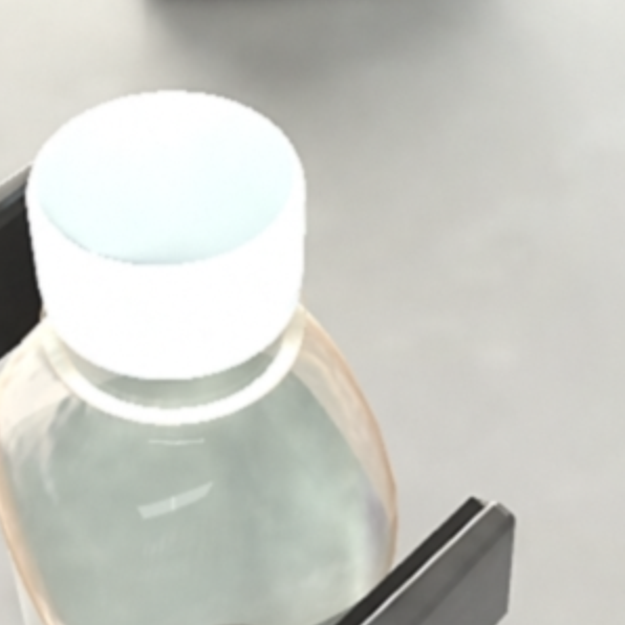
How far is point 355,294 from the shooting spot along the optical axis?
17.06 inches

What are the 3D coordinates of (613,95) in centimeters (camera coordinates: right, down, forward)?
(10.5, -7.6, 50.2)

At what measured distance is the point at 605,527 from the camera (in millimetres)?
379

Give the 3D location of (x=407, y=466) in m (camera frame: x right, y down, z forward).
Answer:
(0.026, 0.043, 0.390)

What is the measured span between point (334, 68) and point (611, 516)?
205mm

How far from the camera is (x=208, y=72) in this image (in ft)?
1.66

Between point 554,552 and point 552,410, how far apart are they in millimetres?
48

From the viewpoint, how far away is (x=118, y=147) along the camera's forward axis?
188 mm

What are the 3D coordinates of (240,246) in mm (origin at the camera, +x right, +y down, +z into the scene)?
(-9, -8, 176)

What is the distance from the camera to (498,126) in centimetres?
48.9

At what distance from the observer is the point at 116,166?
0.607ft

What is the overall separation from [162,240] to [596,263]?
290mm

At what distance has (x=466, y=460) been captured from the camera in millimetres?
392

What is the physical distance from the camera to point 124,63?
1.669ft

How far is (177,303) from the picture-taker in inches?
6.92
